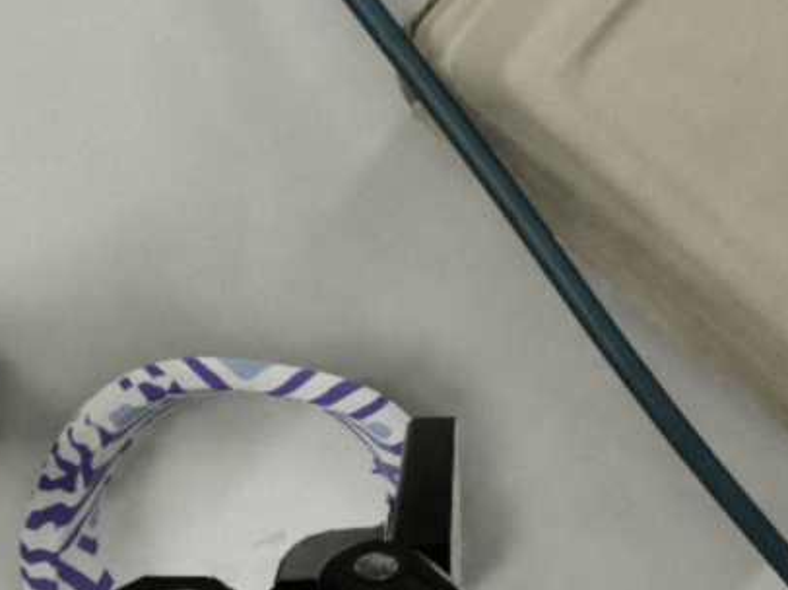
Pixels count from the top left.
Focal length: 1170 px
With respect to the gripper tips, the lateral displacement of the surface at (540, 154) is 10 mm to the left.
The surface at (540, 154) lies ahead of the gripper tips, along the gripper axis, by 197 mm.
